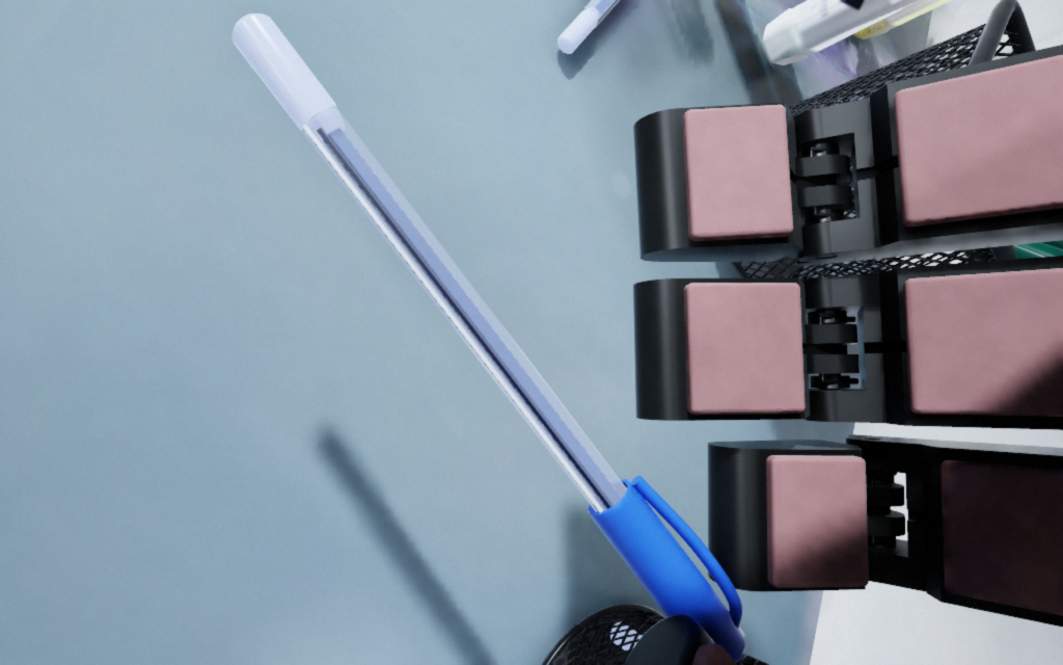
The distance from the camera to the blue-capped pen at [359, 178] is 9.4 cm.
Measured end to end, the blue-capped pen at [359, 178] is approximately 9.9 cm.
